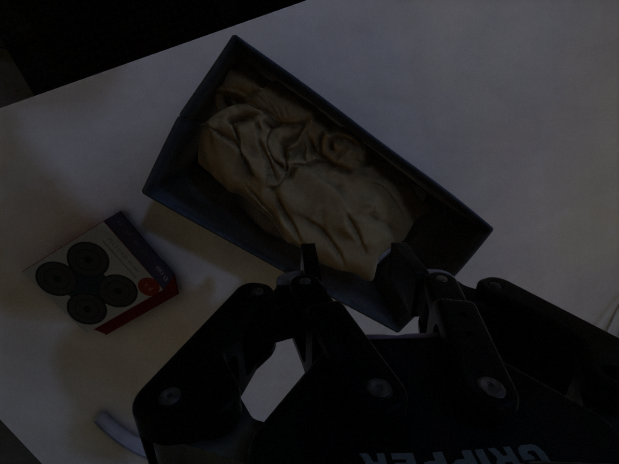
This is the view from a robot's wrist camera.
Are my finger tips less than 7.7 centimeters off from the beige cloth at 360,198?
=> No
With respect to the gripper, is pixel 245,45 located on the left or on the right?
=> Hmm, left.
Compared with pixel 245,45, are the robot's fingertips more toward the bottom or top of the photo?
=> The robot's fingertips are nearer the bottom of the photo than pixel 245,45.
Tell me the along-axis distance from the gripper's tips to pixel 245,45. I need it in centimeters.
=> About 11.7 centimeters.
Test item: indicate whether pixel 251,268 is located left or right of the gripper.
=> The answer is left.
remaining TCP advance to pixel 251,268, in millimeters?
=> 243 millimeters along the approach axis.
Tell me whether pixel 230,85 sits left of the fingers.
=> Yes
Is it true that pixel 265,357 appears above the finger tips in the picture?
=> No.
